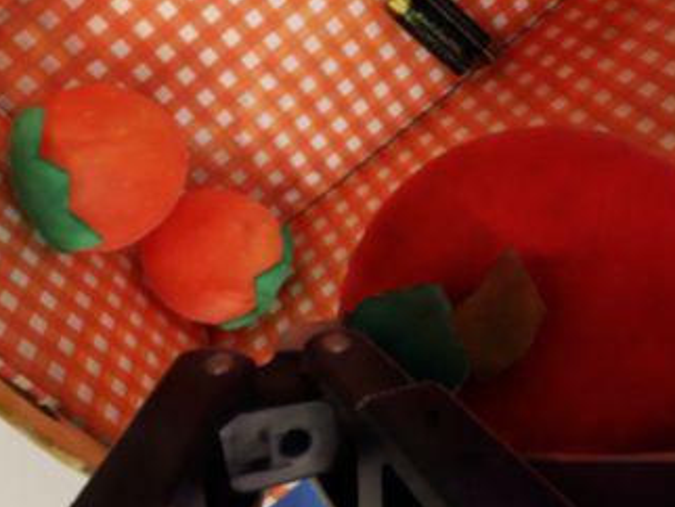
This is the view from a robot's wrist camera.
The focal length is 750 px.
Camera-wise, the battery at (468, 36) or the spot at pixel (84, 361), which is closer?
the spot at pixel (84, 361)
Camera-wise, the round red-orange toy at (112, 145) or the spot at pixel (655, 487), which is closer?
the spot at pixel (655, 487)
Camera-wise, the spot at pixel (585, 495) or the spot at pixel (508, 200), which is closer?
the spot at pixel (585, 495)
Camera-wise, the spot at pixel (267, 296) or the spot at pixel (562, 139), which is closer?
the spot at pixel (562, 139)
Estimate the real-world distance between the battery at (468, 36) and the round red-orange toy at (112, 145).
14.1 cm
What is the distance between the camera and the spot at pixel (196, 491)?
10.0 cm
dist the spot at pixel (196, 491) to the spot at pixel (84, 361)?
13.6 cm
How far does the spot at pixel (585, 495) sit from the spot at pixel (267, 296)?
18.3 cm
